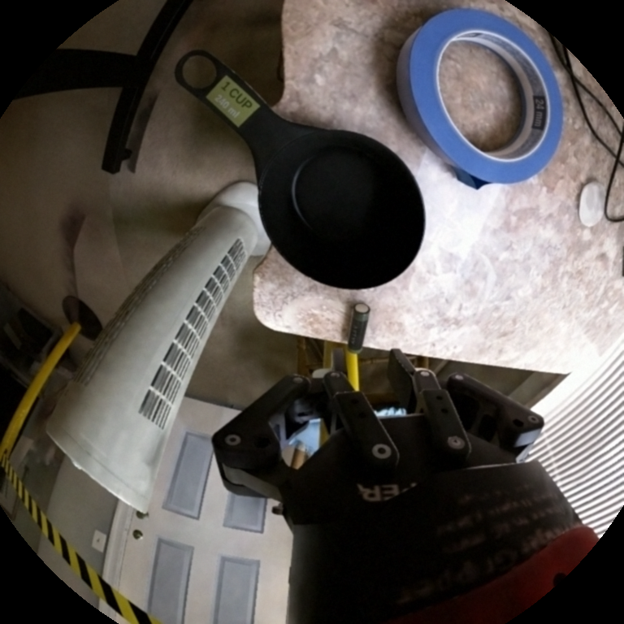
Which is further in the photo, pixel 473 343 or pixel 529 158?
pixel 473 343

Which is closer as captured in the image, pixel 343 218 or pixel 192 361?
pixel 343 218

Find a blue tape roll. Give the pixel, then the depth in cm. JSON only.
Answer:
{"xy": [531, 150], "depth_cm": 8.6}

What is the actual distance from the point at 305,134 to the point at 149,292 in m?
0.35

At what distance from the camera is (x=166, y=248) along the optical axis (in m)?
0.79

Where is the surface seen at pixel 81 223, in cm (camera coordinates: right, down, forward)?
(-95.4, -36.8, 69.1)

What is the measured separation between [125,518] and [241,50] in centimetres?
202.1

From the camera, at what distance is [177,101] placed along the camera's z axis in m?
0.46

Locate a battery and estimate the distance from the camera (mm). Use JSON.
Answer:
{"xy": [353, 348], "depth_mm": 220}

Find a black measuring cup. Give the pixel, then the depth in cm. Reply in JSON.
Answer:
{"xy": [306, 182], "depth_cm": 14.0}

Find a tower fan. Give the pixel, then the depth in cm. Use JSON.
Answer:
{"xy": [110, 403], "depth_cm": 21.3}

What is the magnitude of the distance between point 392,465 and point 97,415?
30.4 centimetres

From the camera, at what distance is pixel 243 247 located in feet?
1.87

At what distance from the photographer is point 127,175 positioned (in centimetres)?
59.3

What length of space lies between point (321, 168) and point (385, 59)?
81 millimetres

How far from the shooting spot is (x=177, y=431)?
1.29 meters

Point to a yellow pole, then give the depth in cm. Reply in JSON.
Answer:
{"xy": [84, 318], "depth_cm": 101.8}

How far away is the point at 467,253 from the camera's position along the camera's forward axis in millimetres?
165

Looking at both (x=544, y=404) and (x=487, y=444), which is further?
(x=544, y=404)

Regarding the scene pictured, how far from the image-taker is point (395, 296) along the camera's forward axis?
0.20m

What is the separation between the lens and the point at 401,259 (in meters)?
0.14

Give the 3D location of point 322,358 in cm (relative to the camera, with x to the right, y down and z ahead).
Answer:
(4.5, 20.8, 111.2)
